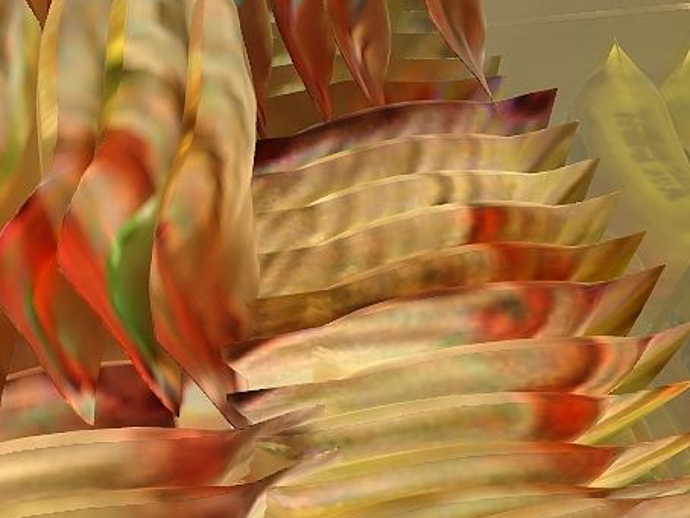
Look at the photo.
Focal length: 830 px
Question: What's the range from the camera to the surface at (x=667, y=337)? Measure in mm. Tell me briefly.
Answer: Roughly 216 millimeters from the viewpoint.

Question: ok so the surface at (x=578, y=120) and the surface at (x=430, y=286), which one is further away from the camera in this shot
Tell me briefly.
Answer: The surface at (x=578, y=120) is further.

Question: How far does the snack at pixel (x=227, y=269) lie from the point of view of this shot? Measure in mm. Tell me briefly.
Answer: 214 millimeters.

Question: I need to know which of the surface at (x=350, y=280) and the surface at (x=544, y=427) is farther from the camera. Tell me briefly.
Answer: The surface at (x=350, y=280) is deeper.

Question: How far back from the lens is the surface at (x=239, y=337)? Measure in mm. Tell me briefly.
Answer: I'd estimate 227 millimeters.

